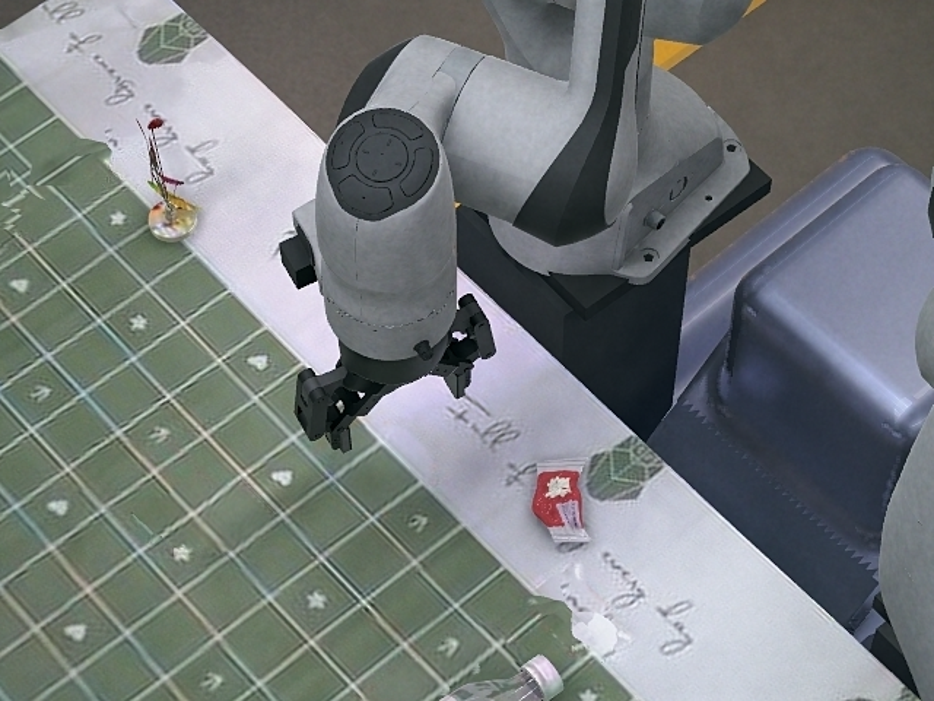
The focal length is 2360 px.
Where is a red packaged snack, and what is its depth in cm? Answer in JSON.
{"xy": [564, 506], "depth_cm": 180.2}
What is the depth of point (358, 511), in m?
1.813
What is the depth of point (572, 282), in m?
1.904
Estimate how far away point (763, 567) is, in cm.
178.3
